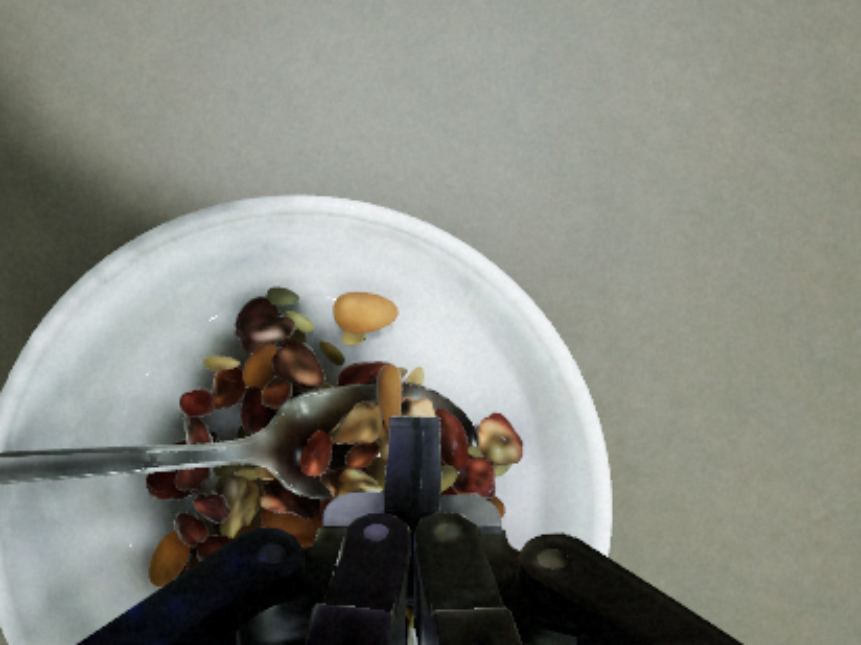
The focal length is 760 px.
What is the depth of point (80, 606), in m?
0.22
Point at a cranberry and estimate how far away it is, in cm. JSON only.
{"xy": [228, 389], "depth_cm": 23.8}
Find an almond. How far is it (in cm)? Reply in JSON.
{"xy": [385, 312], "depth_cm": 23.1}
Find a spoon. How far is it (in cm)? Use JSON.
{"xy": [264, 445], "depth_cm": 22.3}
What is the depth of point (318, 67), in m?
0.26
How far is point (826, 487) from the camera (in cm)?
28.0
